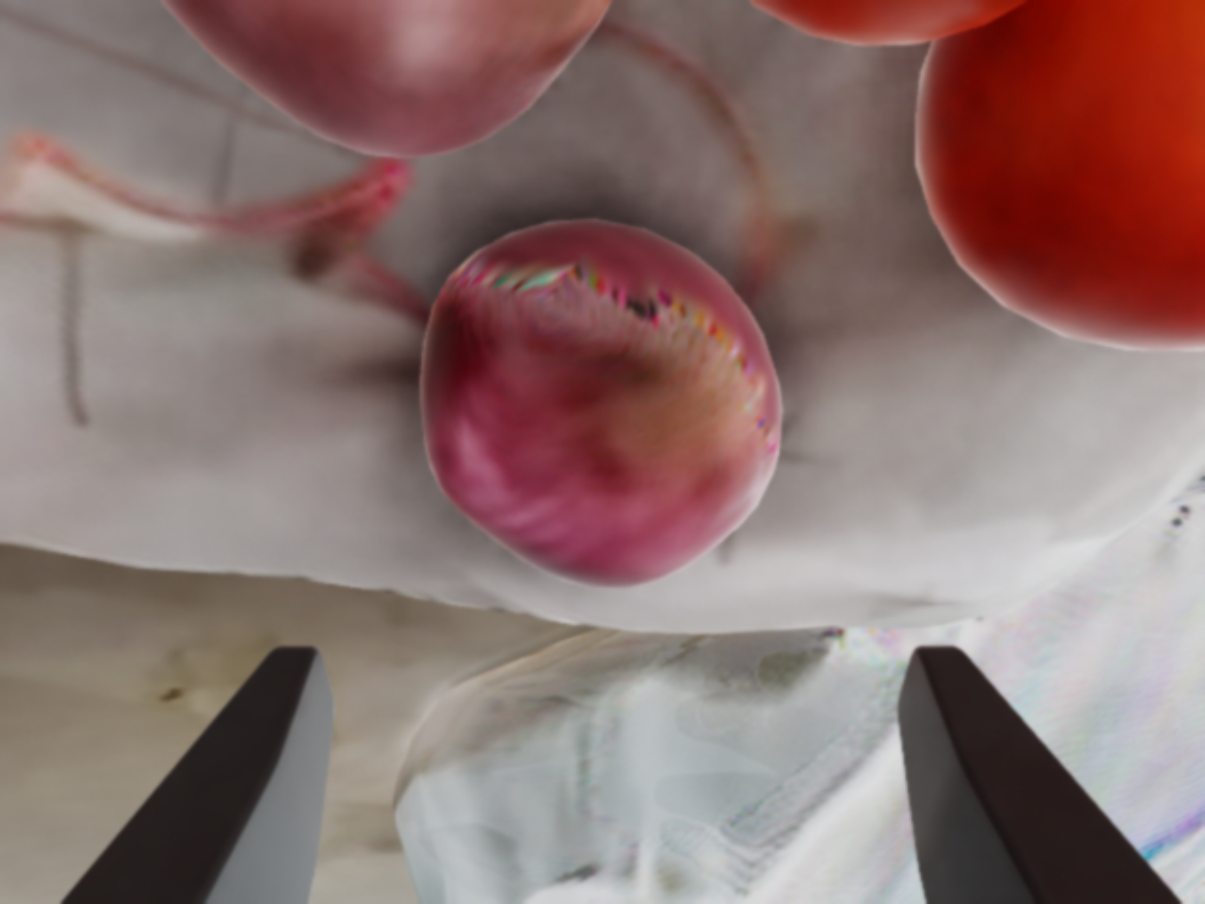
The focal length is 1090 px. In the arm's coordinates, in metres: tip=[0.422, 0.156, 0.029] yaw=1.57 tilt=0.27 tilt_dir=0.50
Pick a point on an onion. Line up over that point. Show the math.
Onion: at (637, 364)
Where the gripper would land: (586, 478)
Offset right in the image ≈ 0.007 m
Offset up in the image ≈ 0.010 m
Image right, in the arm's axes = (cos(yaw), sin(yaw)) = (cos(1.57), sin(1.57)) = (0.001, 1.000)
Image up, in the arm's axes = (-sin(yaw), cos(yaw)) = (-1.000, 0.001)
Move = offset right * image right + offset up * image up = 0.007 * (0.001, 1.000) + 0.010 * (-1.000, 0.001) = (-0.010, 0.007) m
Goal = tip + move = (0.422, 0.156) + (-0.010, 0.007) = (0.412, 0.163) m
Distance to move = sqrt((-0.010)^2 + 0.007^2) = 0.012 m
Already lined up (within 0.02 m)? 0.012 < 0.02, so yes
